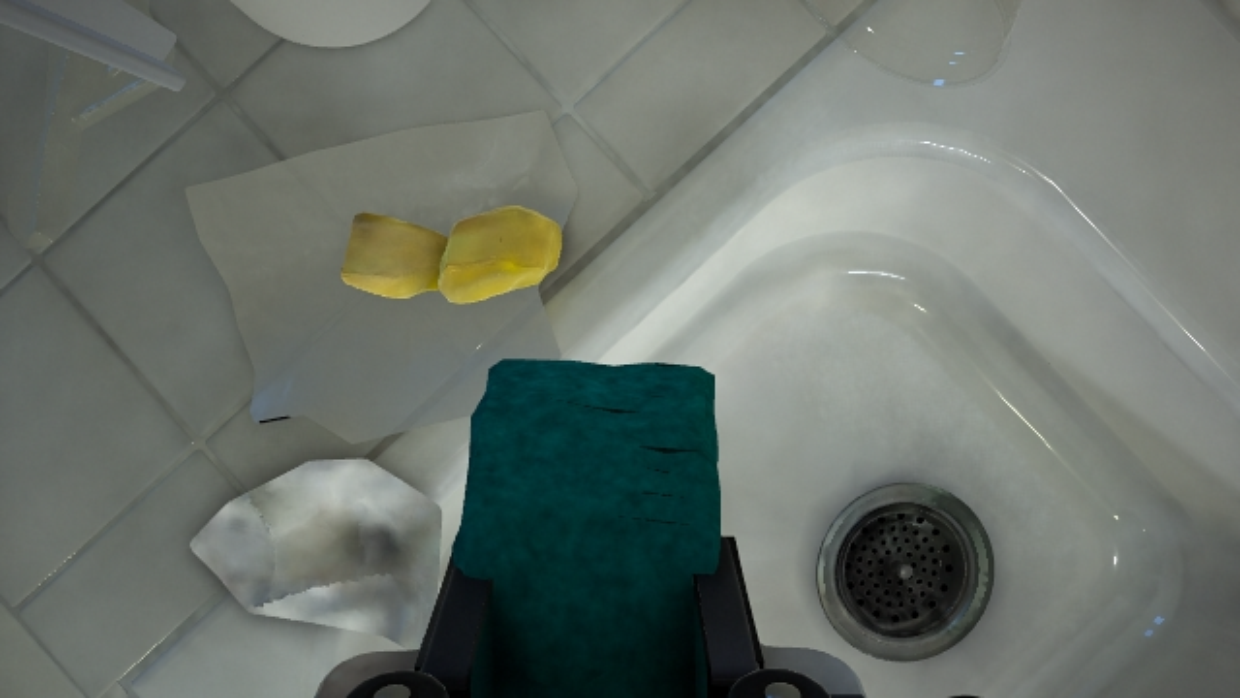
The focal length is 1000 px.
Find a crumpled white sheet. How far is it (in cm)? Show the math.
Location: (278, 551)
Endpoints: (215, 514), (439, 566)
Size in pixels = √((439 − 215)² + (566 − 514)²) = 230 px
Real size ≈ 10.0 cm
Distance from the camera = focal length × real size ÷ size in pixels = 1000 × 10.0 ÷ 230 = 43.5 cm
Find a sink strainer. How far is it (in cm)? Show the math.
Location: (919, 567)
Endpoints: (901, 502), (901, 637)
Size in pixels = 637 − 502 = 135 px
Real size ≈ 8.7 cm
Distance from the camera = focal length × real size ÷ size in pixels = 1000 × 8.7 ÷ 135 = 64.4 cm
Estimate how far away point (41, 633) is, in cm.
44.6
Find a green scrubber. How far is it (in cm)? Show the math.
Location: (619, 524)
Endpoints: (459, 528), (720, 528)
Size in pixels = 720 − 459 = 261 px
Real size ≈ 3.7 cm
Distance from the camera = focal length × real size ÷ size in pixels = 1000 × 3.7 ÷ 261 = 14.2 cm
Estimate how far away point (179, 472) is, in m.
0.45
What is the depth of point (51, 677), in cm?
44.4
